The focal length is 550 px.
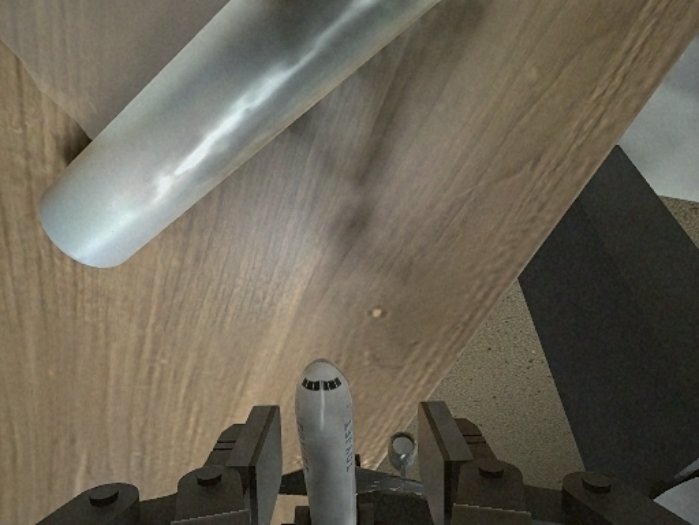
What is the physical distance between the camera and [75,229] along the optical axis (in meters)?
0.218

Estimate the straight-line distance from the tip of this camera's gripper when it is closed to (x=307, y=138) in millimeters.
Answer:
140

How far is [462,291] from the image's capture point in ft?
0.996

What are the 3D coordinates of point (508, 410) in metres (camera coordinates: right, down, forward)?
(0.535, 0.498, 1.861)

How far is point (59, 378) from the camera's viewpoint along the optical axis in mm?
349

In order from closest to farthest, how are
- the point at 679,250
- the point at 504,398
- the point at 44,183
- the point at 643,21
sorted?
the point at 643,21
the point at 44,183
the point at 679,250
the point at 504,398

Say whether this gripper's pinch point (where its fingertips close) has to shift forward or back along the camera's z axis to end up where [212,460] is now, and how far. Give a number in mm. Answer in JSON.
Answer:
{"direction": "back", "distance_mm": 21}

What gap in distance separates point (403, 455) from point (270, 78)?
0.420ft

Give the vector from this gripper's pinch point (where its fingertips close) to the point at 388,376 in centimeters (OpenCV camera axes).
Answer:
(2.5, 2.3, 20.3)

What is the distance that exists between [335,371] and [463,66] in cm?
14.0

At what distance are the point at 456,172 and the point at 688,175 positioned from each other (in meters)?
0.758

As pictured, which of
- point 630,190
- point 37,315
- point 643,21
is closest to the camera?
point 643,21

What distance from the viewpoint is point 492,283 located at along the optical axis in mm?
300

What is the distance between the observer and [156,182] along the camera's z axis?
0.204 meters

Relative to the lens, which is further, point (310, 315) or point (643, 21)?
point (310, 315)

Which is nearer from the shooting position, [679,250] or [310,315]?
[310,315]

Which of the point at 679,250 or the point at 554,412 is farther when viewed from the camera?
the point at 554,412

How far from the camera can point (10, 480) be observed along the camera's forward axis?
43.2 centimetres

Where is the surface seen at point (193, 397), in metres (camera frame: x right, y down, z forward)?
(-0.103, 0.088, 0.364)

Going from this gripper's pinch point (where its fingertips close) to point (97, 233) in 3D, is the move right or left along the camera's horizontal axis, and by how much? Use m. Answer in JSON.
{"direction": "left", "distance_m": 0.100}

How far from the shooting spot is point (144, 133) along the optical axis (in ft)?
0.642

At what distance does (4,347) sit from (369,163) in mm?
248

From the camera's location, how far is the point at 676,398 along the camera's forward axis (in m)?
0.442

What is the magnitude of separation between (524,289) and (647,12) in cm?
52.5

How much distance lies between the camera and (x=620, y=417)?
0.497 meters

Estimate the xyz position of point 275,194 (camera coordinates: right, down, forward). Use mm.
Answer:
(-35, -32, 261)

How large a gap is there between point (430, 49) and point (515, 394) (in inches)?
68.51
